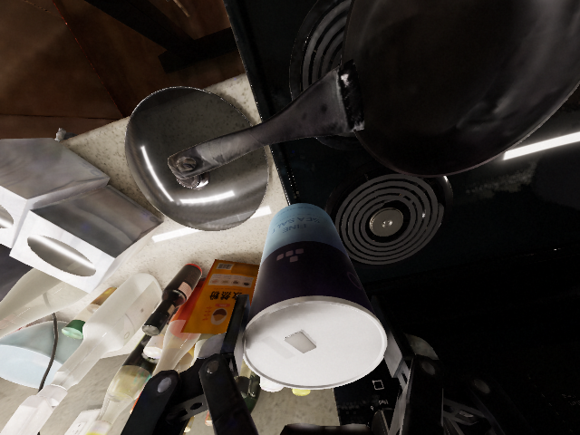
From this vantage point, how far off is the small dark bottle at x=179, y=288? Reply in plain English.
Relative to the camera, the small dark bottle at x=179, y=288 sits at a depth of 386 mm.
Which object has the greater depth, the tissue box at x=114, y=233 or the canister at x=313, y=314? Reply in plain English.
For the tissue box at x=114, y=233 versus the canister at x=313, y=314, the deeper object is the tissue box.
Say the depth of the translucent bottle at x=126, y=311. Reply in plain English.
The depth at the translucent bottle at x=126, y=311 is 391 mm.
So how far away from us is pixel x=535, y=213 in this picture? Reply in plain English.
The photo places pixel x=535, y=213 at a depth of 338 mm.
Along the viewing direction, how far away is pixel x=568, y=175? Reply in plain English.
From the look of it, pixel x=568, y=175 is 307 mm from the camera.
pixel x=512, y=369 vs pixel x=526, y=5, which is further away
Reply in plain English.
Comparing pixel x=512, y=369 with pixel x=526, y=5, the object at greater depth is pixel x=512, y=369.
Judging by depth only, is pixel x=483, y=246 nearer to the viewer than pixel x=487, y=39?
Nope.
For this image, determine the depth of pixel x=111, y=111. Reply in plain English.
Pixel x=111, y=111 sits 925 mm from the camera.
